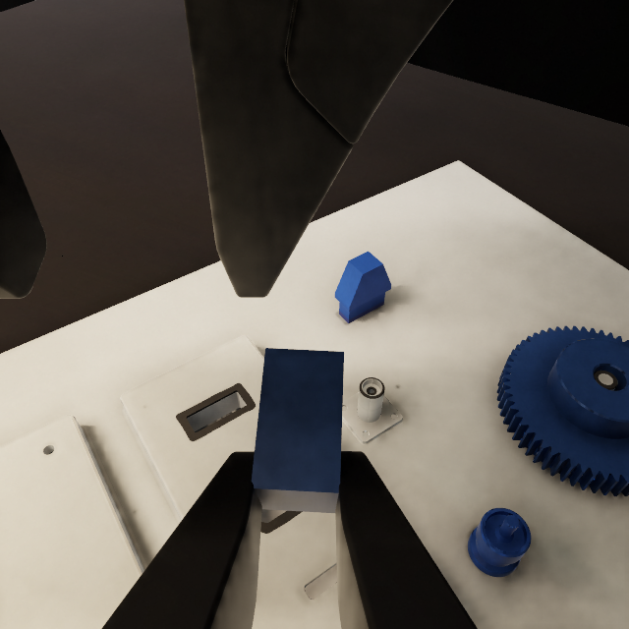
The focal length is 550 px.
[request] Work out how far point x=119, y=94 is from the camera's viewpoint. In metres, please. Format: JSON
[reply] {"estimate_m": 0.369}
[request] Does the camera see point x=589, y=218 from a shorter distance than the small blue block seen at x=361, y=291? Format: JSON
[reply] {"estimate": false}
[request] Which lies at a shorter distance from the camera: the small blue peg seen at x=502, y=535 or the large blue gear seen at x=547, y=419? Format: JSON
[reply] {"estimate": "small blue peg"}
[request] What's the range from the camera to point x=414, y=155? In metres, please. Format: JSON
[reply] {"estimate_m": 0.317}
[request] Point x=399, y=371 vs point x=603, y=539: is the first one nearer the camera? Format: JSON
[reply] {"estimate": false}
